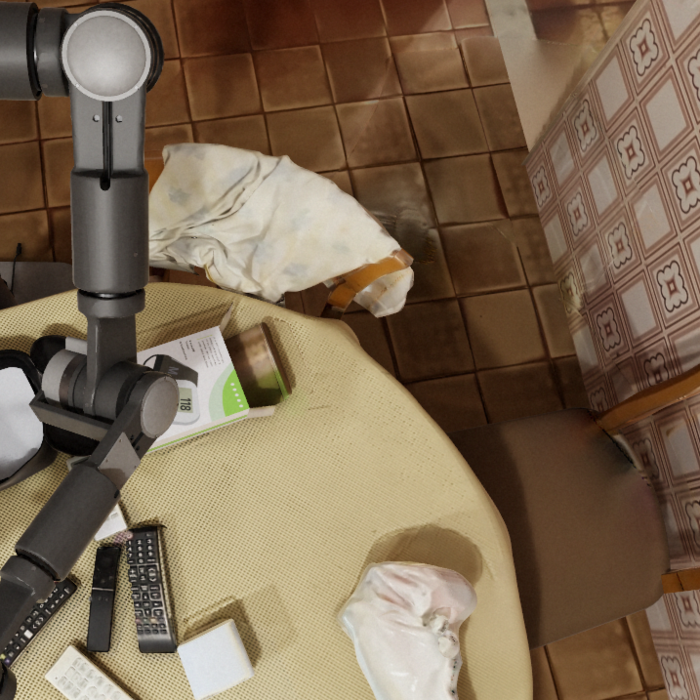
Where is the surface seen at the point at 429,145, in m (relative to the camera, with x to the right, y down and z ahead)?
(0.215, -0.561, 2.431)

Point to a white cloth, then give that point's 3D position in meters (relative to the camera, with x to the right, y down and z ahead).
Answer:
(240, 236), at (-0.169, -0.175, 1.352)

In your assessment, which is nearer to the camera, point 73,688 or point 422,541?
point 73,688

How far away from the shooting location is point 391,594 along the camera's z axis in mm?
1175

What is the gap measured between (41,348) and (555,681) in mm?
1448

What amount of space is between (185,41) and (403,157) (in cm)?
69.1

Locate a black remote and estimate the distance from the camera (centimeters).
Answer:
(141,549), 124.2 centimeters

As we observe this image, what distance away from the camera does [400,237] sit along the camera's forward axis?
7.698 feet

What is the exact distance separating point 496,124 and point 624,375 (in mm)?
814

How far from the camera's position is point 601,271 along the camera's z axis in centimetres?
212.7

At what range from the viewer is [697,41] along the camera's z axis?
1.63 m

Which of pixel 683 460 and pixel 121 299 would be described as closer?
pixel 121 299

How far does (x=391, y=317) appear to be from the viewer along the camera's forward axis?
7.492ft

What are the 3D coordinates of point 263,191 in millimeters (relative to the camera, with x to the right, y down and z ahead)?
(-128, -233, 1288)

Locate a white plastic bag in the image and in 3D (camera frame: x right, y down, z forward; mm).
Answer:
(414, 693), at (79, 430, 1162)

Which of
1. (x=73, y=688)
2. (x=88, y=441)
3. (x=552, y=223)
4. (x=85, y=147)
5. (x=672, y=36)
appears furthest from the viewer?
(x=552, y=223)

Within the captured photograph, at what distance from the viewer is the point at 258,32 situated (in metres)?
2.45

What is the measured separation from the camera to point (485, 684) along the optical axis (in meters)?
1.29

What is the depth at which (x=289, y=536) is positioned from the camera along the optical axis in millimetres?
1302

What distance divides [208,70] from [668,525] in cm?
162.0
